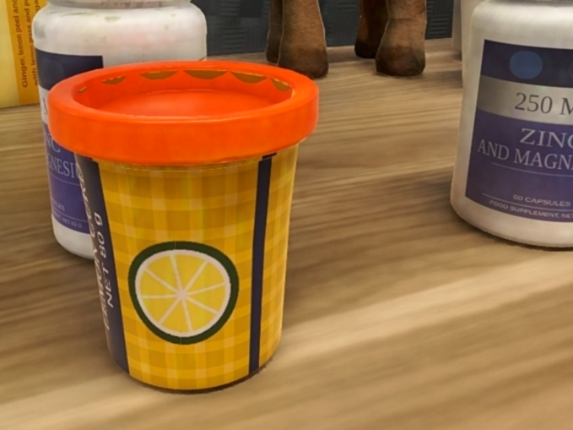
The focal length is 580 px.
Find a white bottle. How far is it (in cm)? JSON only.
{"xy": [524, 78], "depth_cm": 15.2}
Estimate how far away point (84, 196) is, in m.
0.11
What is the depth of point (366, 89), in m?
0.34
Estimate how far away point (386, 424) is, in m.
0.10
